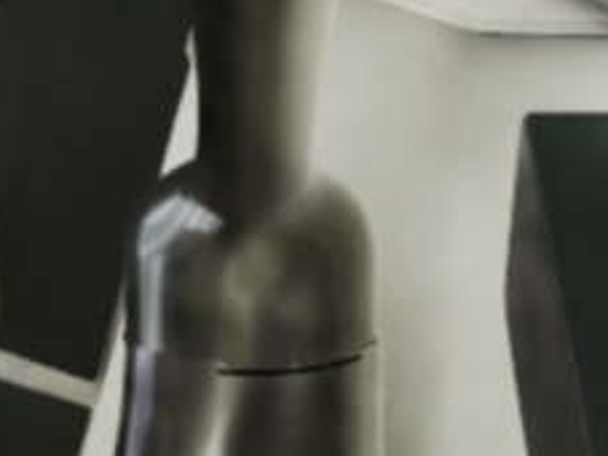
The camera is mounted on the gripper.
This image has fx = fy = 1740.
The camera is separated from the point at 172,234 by 235 mm.
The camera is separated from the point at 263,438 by 237 mm.
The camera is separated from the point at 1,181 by 331 mm.
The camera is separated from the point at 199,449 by 237 mm.
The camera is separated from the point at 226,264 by 232 mm.
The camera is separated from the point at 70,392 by 351 mm.
